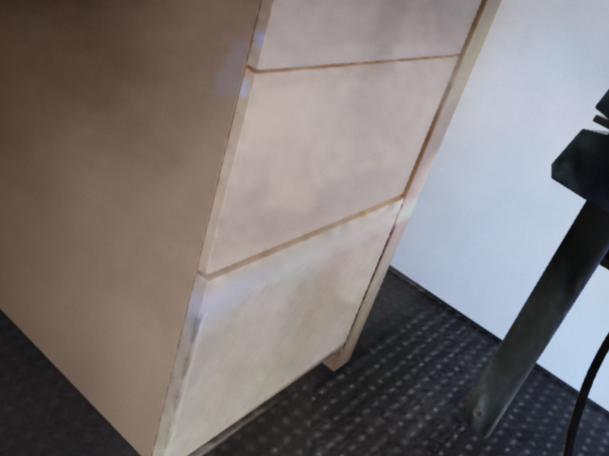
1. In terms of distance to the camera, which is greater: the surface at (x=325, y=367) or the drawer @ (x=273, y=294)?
The surface at (x=325, y=367) is more distant.
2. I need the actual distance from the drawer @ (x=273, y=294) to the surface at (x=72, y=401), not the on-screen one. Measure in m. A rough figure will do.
Just about 0.37 m.
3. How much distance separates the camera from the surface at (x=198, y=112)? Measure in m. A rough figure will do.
It's 0.57 m away.
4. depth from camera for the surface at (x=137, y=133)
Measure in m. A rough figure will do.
I'd estimate 0.63 m.
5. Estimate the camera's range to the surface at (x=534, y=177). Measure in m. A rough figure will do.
I'd estimate 1.18 m.
